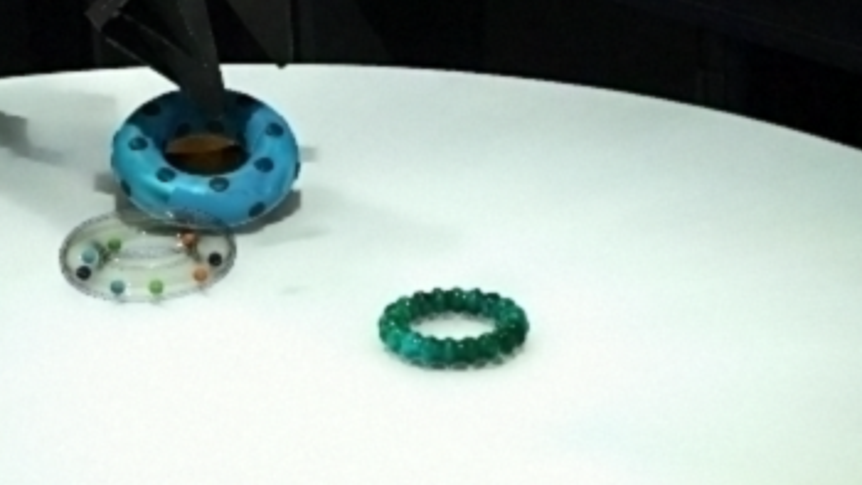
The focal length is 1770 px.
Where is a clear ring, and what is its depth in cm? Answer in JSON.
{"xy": [121, 272], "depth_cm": 80.4}
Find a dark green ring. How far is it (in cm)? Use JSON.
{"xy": [407, 340], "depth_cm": 74.1}
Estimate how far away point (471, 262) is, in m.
0.849
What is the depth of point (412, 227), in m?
0.895
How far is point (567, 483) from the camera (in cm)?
64.3
